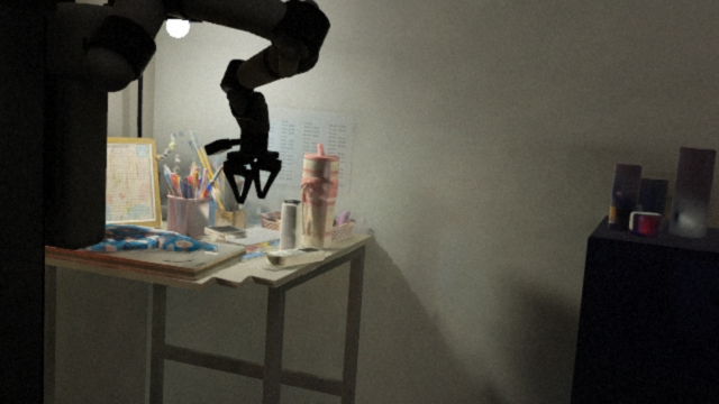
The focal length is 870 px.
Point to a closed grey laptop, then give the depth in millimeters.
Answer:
(118, 258), 1787 millimeters

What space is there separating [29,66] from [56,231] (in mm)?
283

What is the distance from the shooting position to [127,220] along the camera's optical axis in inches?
85.35

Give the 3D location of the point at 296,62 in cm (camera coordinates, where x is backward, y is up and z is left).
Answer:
(-143.3, 23.1, 10.5)

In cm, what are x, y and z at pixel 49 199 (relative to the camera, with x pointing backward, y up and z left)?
(-144.1, 0.5, 51.3)

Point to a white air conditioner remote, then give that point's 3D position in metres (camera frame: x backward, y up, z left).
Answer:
(290, 258), at (-1.889, -0.123, 0.150)

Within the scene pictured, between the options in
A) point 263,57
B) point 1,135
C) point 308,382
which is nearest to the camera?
point 1,135

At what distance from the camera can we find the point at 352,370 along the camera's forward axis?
2342 millimetres

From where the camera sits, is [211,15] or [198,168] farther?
[198,168]

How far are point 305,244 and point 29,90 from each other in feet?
2.898

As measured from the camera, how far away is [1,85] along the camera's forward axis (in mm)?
1307

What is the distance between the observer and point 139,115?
2.322 metres

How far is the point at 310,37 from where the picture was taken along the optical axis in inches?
55.03

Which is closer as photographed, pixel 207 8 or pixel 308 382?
pixel 207 8

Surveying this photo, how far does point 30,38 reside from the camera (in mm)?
1352

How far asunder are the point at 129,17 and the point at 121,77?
0.102 meters

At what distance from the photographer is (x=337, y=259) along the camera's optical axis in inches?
84.23

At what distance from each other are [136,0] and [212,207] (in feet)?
3.071

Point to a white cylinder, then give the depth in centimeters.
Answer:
(293,222), 197.3 centimeters

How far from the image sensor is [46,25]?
139.3 cm
